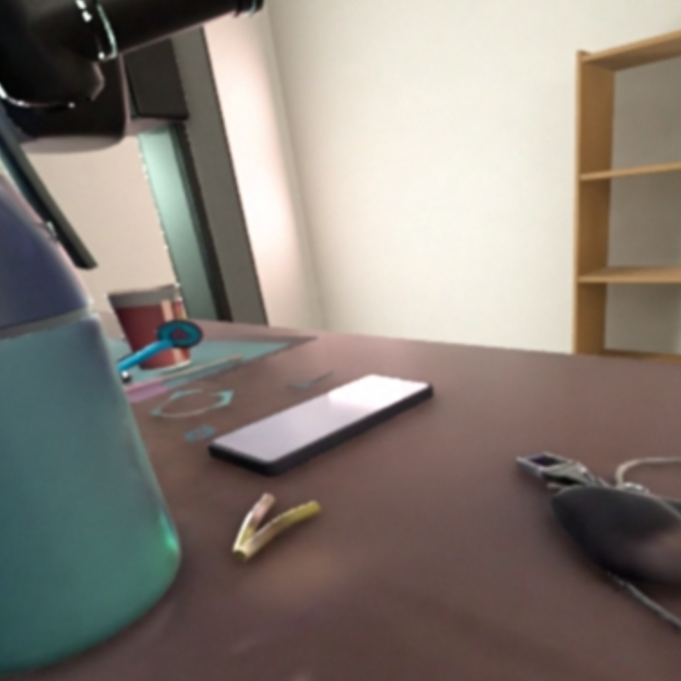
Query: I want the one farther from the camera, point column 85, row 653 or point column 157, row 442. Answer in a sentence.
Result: That would be point column 157, row 442.
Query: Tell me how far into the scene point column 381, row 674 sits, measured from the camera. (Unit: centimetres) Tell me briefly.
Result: Maybe 16 centimetres.
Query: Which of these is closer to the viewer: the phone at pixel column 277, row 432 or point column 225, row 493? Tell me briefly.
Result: point column 225, row 493
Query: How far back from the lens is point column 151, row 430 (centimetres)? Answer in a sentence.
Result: Its depth is about 44 centimetres.
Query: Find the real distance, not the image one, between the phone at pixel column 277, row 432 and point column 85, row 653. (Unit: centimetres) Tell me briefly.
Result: Around 18 centimetres.
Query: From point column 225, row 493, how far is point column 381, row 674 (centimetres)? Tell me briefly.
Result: About 17 centimetres.
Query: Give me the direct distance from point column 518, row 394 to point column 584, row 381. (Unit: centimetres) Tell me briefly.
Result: About 6 centimetres.
